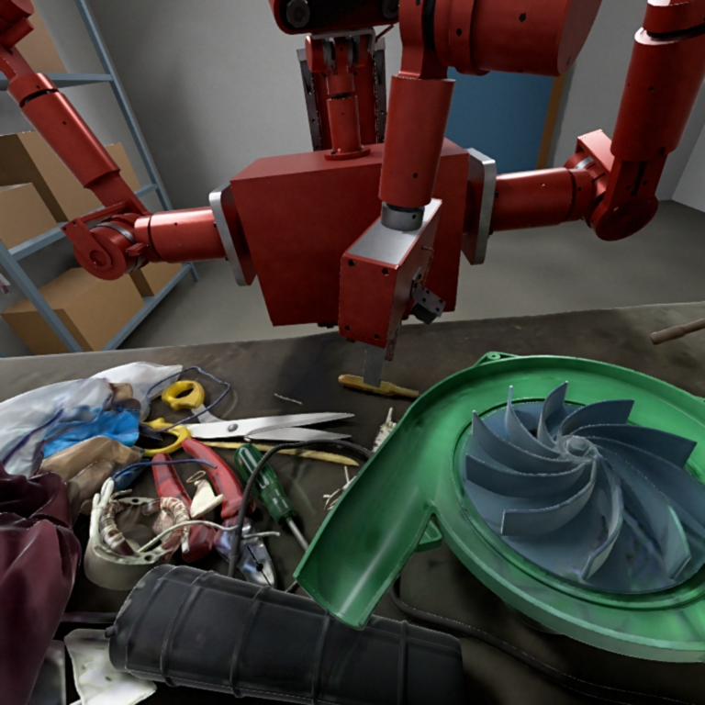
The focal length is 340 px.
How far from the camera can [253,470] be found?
0.330 meters

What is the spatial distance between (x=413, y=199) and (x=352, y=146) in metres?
0.267

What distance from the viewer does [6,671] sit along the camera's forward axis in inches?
7.33

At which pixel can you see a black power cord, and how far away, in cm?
(407, 609), 25.0 cm

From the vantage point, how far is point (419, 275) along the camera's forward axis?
0.330m

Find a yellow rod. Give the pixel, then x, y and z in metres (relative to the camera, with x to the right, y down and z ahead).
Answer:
(320, 454), at (-0.034, 0.110, 0.367)

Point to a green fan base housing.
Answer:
(574,489)

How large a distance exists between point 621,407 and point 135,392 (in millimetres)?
512

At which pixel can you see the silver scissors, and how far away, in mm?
[245, 430], 400 mm

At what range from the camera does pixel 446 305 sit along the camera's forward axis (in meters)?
0.547

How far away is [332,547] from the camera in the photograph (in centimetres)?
17.3

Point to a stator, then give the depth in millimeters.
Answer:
[165, 514], 305 millimeters

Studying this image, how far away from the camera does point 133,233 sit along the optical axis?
539 millimetres

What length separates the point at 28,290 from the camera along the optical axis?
52.28 inches

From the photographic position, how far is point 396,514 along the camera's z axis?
0.621 feet

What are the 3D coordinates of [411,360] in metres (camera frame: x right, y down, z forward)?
(0.081, 0.011, 0.470)

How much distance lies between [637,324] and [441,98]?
0.433 metres

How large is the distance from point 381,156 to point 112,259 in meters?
0.421

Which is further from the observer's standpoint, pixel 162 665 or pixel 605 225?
pixel 605 225

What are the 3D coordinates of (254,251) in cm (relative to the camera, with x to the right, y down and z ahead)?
(-14.1, -14.7, 49.5)

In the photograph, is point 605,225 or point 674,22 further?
point 605,225

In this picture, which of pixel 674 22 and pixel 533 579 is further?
pixel 674 22
